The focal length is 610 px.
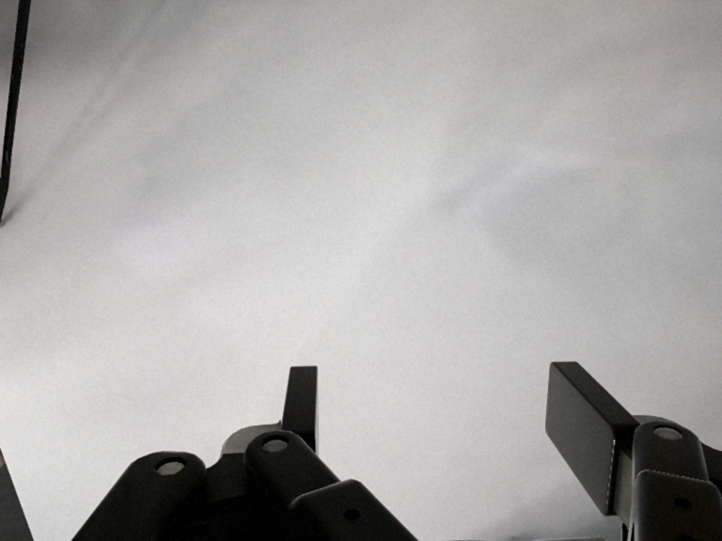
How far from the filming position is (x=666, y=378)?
1.342 ft

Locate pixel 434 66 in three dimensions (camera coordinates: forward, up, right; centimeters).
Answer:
(35.9, 12.1, 4.4)

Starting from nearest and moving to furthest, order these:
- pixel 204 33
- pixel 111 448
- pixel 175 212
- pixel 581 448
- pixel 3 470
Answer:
pixel 581 448
pixel 204 33
pixel 175 212
pixel 111 448
pixel 3 470

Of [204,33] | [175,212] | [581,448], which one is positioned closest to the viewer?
[581,448]

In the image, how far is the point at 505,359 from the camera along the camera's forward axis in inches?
15.85

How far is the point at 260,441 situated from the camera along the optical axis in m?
0.114

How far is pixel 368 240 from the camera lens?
1.253 ft

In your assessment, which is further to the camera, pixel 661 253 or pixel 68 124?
pixel 661 253

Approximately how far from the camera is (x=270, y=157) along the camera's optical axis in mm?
368

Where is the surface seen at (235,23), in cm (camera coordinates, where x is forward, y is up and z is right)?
(35.0, 14.3, -7.3)

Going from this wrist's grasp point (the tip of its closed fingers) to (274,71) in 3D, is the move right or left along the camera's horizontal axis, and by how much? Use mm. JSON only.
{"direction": "left", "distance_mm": 70}

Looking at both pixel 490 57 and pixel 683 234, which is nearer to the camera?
pixel 490 57

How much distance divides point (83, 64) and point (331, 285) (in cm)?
19.7

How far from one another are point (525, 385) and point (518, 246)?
0.315 ft

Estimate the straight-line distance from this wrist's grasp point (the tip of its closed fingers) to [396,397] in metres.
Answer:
0.244

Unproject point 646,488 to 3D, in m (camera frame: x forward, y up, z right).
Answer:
(0.095, -0.034, 0.045)

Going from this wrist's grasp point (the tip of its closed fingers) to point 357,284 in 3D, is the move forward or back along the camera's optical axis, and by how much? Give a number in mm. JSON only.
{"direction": "forward", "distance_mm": 220}

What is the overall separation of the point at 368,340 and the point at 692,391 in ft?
0.733

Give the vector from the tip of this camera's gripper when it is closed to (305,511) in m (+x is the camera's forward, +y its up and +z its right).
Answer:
(-0.079, -0.002, -0.027)

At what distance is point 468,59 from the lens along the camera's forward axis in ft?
1.176

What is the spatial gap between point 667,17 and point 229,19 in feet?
0.839

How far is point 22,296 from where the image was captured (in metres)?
0.384

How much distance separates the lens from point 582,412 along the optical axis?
14.2 cm

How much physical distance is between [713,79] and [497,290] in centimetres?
18.0

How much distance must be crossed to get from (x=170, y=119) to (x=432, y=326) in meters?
0.207

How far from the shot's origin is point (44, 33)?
0.349 m

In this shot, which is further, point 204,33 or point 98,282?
point 98,282
